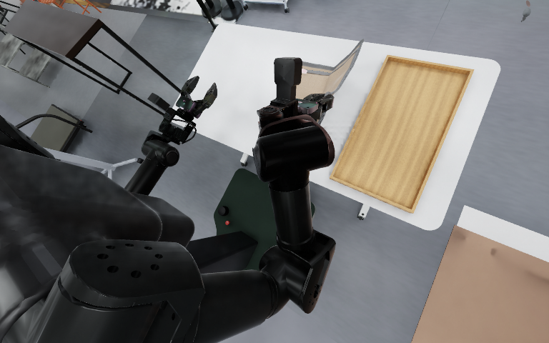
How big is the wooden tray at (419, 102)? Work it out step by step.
Physical size ≈ 48.0 cm
Opposite edges: (371, 192), (424, 67)
Apparent size = √((424 - 371)² + (192 - 67)²) = 136 px
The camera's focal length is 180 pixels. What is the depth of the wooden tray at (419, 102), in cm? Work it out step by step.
Distance = focal length · physical size / apparent size = 180 · 48.0 / 136 = 63.5 cm
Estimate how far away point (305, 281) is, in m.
0.326
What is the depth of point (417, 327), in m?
1.077
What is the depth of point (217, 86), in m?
0.883
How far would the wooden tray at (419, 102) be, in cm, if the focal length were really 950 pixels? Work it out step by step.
Distance = focal length · physical size / apparent size = 950 · 48.0 / 136 = 335.3 cm
